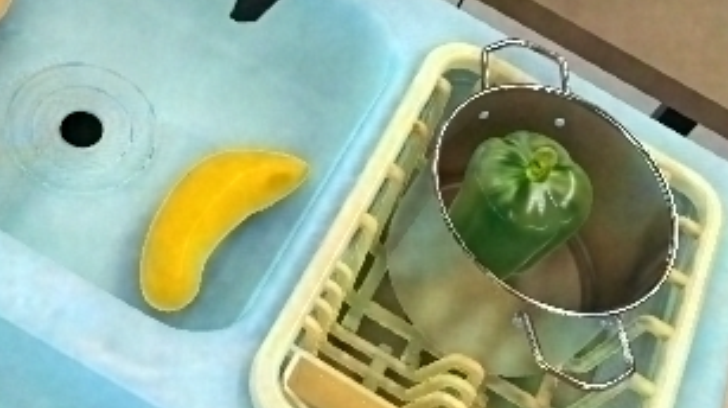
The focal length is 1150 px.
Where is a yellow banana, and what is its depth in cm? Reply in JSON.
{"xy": [171, 281], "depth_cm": 41.8}
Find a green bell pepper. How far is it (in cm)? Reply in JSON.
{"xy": [499, 205], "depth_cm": 41.9}
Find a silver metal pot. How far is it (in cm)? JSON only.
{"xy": [556, 314], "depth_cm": 39.4}
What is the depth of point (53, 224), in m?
0.44
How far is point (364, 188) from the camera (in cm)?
41.1
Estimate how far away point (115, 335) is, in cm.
36.2
